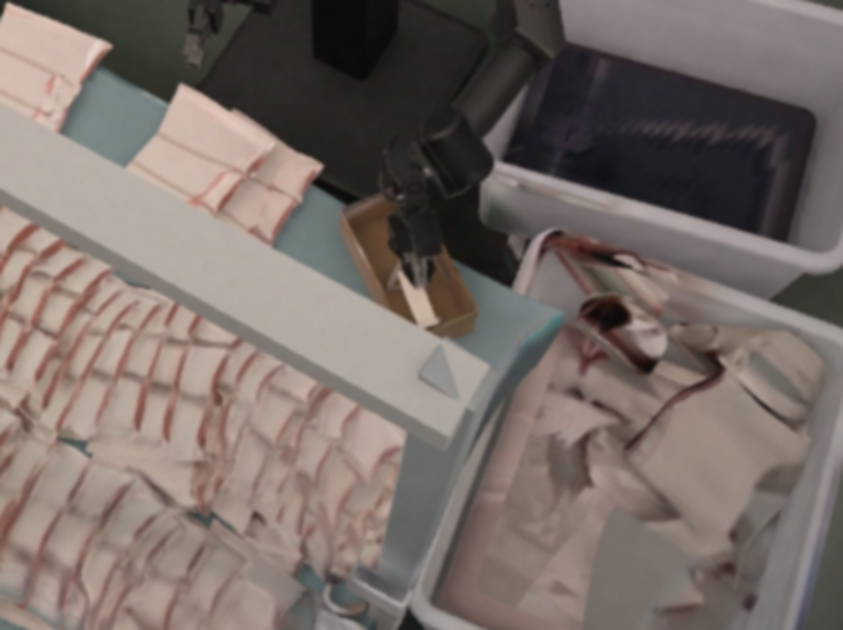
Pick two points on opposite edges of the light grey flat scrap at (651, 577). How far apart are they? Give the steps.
Physical size ≈ 30.0 cm
Endpoints: (594, 559), (750, 608)
Size in the image = √((750 - 594)² + (608 - 559)²) = 164 px
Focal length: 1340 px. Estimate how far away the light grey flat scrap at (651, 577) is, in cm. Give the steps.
Depth = focal length × physical size / size in the image = 1340 × 30.0 / 164 = 245.1 cm
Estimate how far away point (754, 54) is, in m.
2.77
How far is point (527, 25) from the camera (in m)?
2.13
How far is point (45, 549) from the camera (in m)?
2.20
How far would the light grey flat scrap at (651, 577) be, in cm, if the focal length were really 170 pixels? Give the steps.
Depth = focal length × physical size / size in the image = 170 × 30.0 / 164 = 31.1 cm
